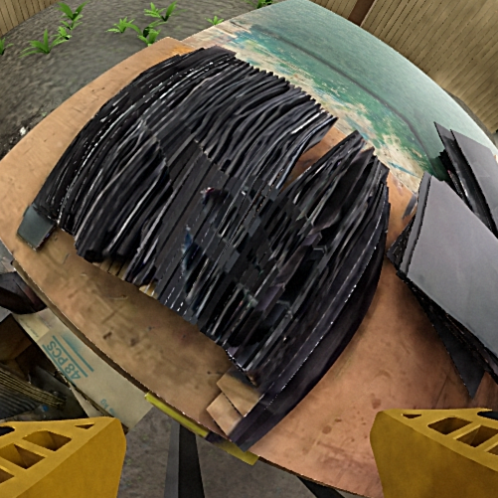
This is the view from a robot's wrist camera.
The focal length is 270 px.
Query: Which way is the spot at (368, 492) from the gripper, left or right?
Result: right
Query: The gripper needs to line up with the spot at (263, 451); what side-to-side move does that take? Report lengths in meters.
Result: right: 0.017 meters
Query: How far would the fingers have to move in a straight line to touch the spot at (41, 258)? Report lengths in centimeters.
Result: 18.8 centimeters
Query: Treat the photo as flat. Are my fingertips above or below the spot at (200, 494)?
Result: above
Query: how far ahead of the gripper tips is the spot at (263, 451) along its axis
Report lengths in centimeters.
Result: 7.4 centimeters
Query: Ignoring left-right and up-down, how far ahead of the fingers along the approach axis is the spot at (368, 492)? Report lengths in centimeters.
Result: 5.9 centimeters
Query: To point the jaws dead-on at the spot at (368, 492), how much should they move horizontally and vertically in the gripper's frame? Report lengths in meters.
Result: right: 0.118 meters; down: 0.174 meters
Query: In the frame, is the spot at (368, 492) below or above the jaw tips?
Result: below
